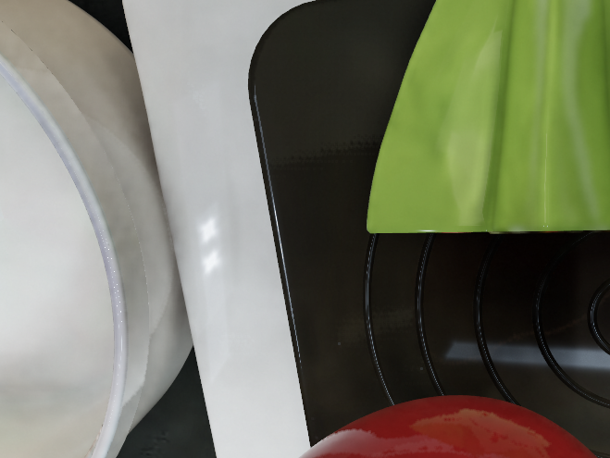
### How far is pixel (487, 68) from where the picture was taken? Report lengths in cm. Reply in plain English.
From where the picture was taken, pixel (487, 68) is about 13.4cm away.

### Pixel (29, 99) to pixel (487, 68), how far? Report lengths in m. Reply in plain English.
The segment joining pixel (29, 99) and pixel (487, 68) has a length of 0.069m.

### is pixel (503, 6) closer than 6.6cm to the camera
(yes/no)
no

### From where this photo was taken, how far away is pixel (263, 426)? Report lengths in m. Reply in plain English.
Pixel (263, 426) lies at roughly 0.188m from the camera.

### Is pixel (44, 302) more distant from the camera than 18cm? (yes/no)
yes

